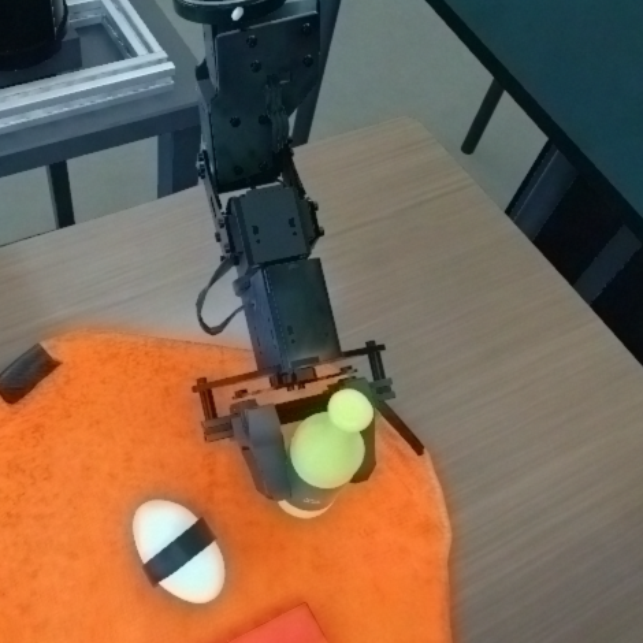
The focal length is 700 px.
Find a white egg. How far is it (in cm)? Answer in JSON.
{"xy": [166, 541], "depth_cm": 33.7}
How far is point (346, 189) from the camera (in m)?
0.515
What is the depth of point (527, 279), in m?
0.488
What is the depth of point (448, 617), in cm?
36.7
